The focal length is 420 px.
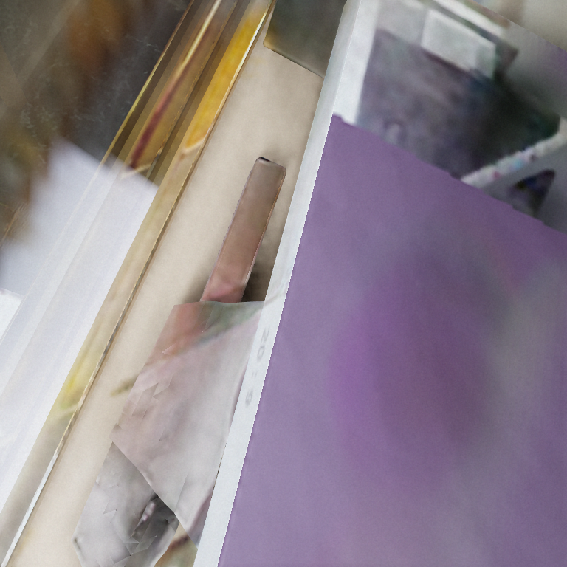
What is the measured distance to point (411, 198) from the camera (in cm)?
7.2

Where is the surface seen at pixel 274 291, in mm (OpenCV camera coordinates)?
(-2, 1, 70)

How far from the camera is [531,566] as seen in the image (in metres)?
0.064

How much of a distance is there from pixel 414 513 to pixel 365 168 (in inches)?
2.08

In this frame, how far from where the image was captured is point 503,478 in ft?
0.215

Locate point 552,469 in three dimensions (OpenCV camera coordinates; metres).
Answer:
(0.043, 0.030, 0.068)

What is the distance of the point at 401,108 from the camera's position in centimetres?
7.5

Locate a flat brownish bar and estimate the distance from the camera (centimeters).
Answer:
(265, 196), 11.1 centimeters

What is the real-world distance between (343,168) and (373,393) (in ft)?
0.117

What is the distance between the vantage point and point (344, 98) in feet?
0.236

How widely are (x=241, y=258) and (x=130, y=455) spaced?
0.050 metres

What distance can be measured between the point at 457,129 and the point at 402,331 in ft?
0.132

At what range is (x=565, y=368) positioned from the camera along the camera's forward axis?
0.242 feet

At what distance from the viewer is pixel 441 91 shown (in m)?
0.079

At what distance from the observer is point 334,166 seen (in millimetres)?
68
